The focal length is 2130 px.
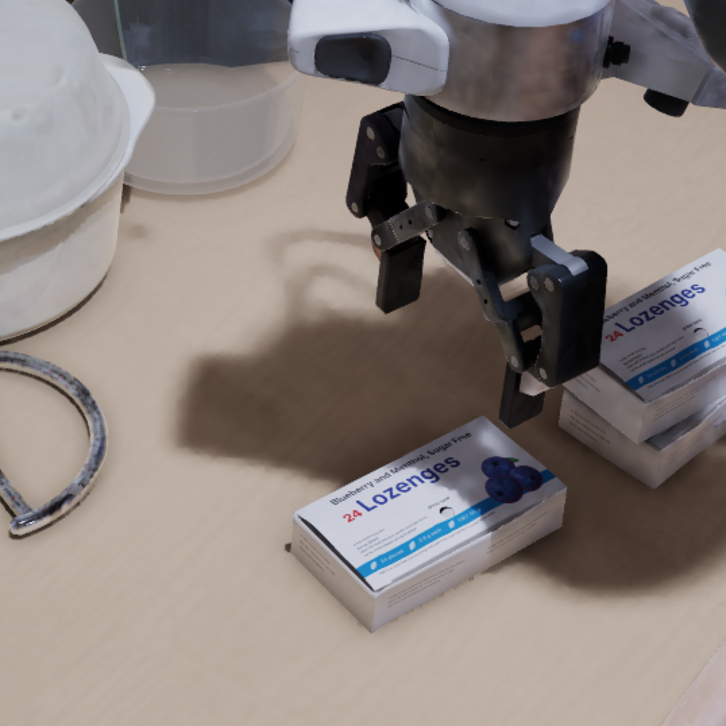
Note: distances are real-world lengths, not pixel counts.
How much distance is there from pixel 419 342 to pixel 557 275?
0.277m

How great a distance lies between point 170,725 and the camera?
0.955 meters

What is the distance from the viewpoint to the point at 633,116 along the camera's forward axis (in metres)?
1.336

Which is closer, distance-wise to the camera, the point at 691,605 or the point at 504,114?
the point at 504,114

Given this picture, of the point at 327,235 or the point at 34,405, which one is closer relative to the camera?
the point at 34,405

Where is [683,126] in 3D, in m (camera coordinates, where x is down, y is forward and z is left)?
(-0.149, 1.331, -0.201)

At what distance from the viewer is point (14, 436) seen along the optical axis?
1.090 metres

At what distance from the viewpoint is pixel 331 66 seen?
0.862m

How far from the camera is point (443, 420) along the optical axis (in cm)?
111.6

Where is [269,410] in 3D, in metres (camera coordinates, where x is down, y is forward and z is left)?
(0.025, 1.114, 0.049)

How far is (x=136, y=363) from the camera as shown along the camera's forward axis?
3.729 feet

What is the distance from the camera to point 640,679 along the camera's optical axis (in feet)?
3.246

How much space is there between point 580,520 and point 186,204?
325mm

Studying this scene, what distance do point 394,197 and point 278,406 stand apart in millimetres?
164

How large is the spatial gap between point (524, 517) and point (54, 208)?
0.288 metres

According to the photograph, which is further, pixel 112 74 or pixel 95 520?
pixel 112 74

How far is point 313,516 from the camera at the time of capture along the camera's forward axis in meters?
1.015

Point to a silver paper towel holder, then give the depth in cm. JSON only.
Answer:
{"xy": [77, 392], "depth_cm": 110.4}
